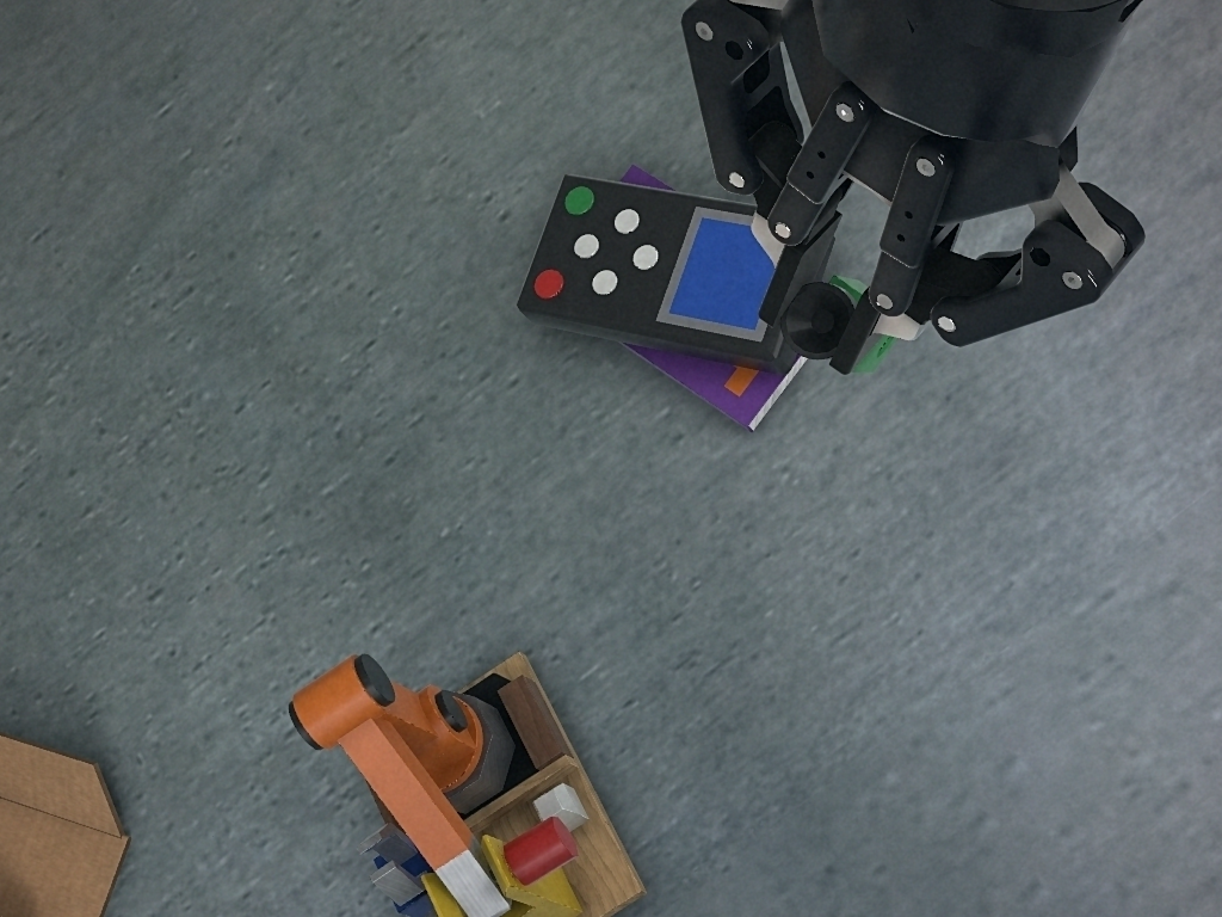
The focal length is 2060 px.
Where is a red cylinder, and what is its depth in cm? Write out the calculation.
Position in the image: (528, 862)
Edges: (510, 869), (570, 832)
Apparent size = √((570 - 510)² + (869 - 832)²) = 70 px
Actual size ≈ 2.4 cm
Distance from the camera = focal length · actual size / apparent size = 2060 · 2.4 / 70 = 70.6 cm
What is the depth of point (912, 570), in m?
0.733
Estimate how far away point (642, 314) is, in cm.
77.8
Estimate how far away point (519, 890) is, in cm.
68.2
